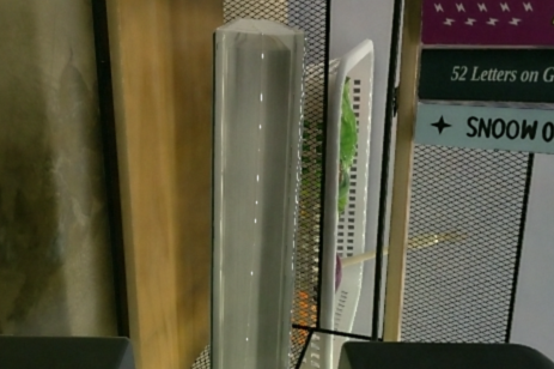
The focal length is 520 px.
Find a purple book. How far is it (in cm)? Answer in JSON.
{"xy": [531, 11], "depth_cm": 21.7}
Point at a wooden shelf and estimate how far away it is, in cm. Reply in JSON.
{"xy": [166, 77], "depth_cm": 33.2}
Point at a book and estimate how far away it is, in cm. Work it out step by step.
Position in the image: (266, 231)
Opposite edges: (210, 226), (297, 227)
Size in the image = sqrt((297 - 210)^2 + (227 - 226)^2) = 87 px
Physical size ≈ 1.4 cm
Depth = focal length * physical size / size in the image = 520 * 1.4 / 87 = 8.4 cm
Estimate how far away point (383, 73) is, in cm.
66.7
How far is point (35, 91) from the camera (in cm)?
24.2
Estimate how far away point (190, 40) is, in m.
0.36
